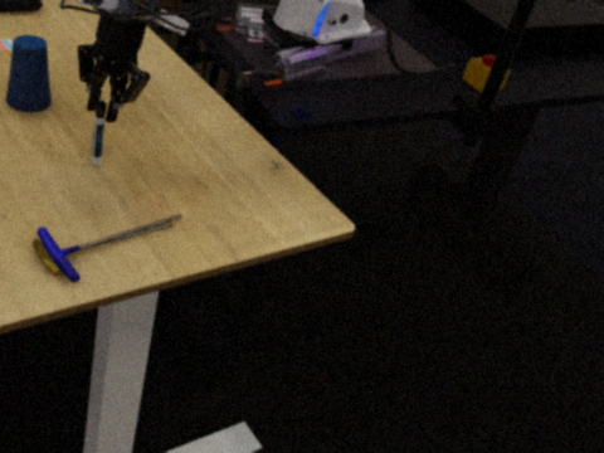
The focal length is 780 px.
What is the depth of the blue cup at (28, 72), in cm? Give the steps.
Real size: about 13.9 cm
Edge pixels: (28, 35), (28, 111)
Size in pixels = 111 - 35 = 76 px
Distance from the camera = focal length * real size / size in pixels = 780 * 13.9 / 76 = 142.7 cm
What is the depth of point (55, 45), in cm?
169.4
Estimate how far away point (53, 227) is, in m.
1.215
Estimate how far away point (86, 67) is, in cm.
130.8
